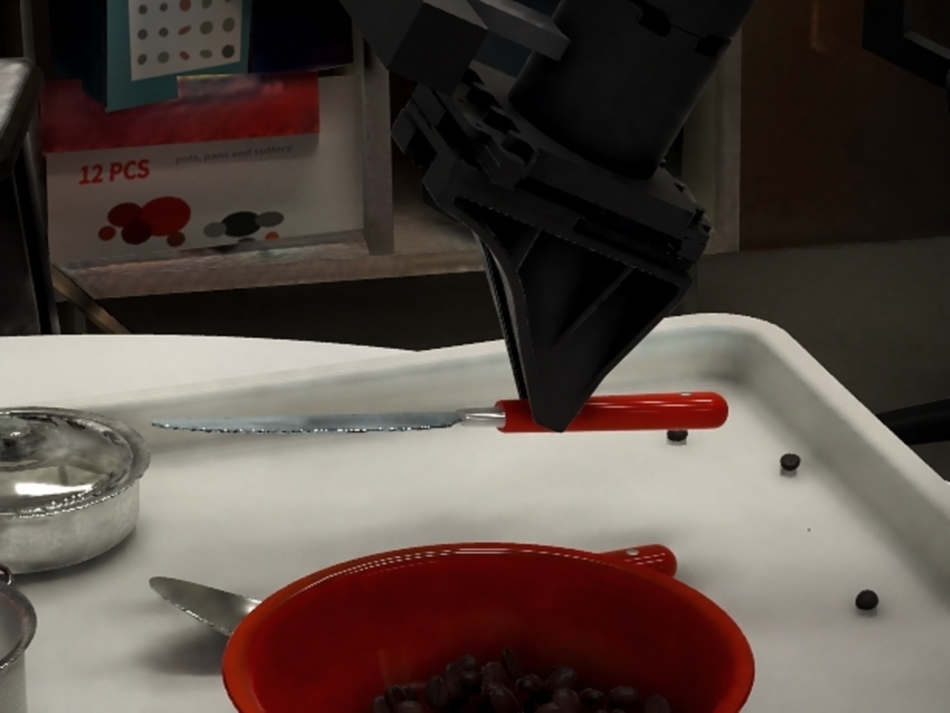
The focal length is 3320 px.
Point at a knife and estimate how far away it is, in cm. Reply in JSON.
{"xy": [523, 417], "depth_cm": 117.9}
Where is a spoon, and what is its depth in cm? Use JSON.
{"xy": [227, 605], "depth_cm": 116.0}
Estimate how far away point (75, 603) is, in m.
1.18
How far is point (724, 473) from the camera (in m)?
1.28
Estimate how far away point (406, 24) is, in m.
1.05
